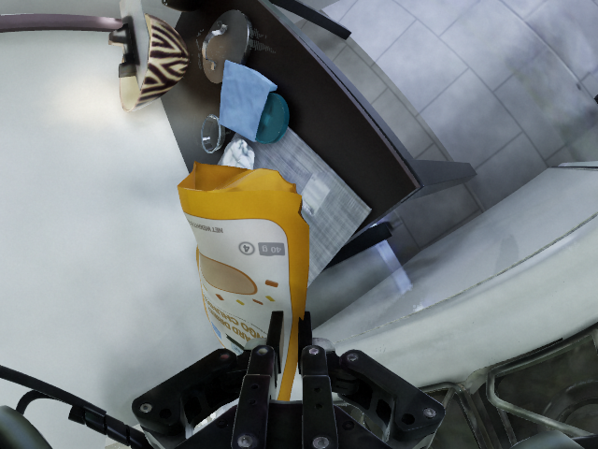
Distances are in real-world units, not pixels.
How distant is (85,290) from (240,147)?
450 mm

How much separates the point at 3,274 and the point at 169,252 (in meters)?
0.409

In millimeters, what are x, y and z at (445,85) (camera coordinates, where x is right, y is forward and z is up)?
(555, 941, 526)

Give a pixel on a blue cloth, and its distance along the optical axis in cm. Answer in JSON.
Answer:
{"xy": [244, 112], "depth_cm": 57.0}

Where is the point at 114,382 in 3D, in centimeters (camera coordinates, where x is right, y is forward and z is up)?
(-35.8, 43.8, -30.5)

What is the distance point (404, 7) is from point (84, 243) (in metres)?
1.385

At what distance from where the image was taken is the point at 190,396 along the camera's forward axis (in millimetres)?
108

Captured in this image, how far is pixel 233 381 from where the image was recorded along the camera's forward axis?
129mm

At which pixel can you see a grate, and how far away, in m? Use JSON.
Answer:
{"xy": [494, 399], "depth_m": 0.170}

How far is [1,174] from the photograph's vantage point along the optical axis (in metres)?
0.450

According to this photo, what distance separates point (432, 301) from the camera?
0.277 m

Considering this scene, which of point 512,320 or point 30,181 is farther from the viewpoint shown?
point 30,181

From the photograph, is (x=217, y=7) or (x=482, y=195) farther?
(x=482, y=195)

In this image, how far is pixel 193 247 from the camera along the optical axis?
0.714 metres

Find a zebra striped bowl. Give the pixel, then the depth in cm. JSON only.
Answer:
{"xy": [169, 44], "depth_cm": 61.1}

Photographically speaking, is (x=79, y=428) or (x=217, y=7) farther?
(x=217, y=7)

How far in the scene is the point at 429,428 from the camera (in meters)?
0.087

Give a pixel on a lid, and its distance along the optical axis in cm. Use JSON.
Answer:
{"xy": [224, 46], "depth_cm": 57.4}

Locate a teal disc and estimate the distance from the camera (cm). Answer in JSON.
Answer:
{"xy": [273, 121], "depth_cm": 52.7}

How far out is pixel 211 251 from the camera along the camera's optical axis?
6.89 inches

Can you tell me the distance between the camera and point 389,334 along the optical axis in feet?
0.859

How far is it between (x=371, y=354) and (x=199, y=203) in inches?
8.84
